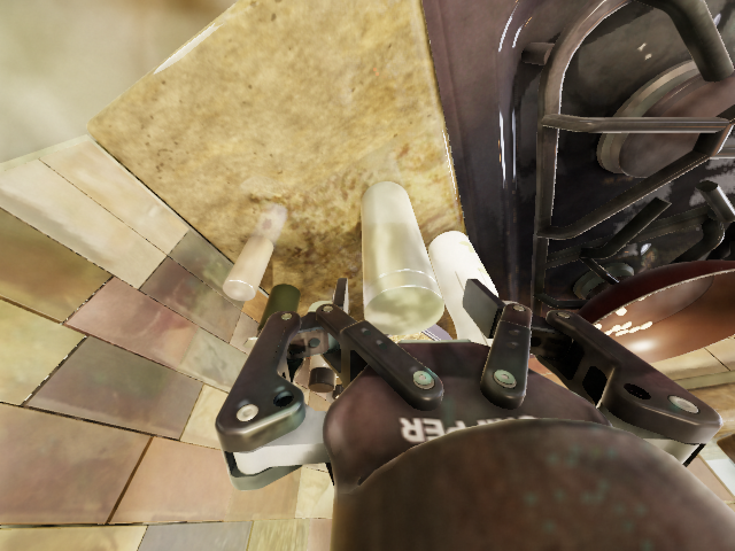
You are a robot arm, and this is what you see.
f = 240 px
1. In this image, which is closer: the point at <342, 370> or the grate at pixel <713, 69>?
Going with the point at <342, 370>.
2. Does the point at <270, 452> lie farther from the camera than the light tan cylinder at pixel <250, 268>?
no
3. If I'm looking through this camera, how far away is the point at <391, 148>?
It's 9.2 in away.
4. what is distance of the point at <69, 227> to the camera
Roughly 7.3 in.
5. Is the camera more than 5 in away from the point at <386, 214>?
yes
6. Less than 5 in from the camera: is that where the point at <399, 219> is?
no
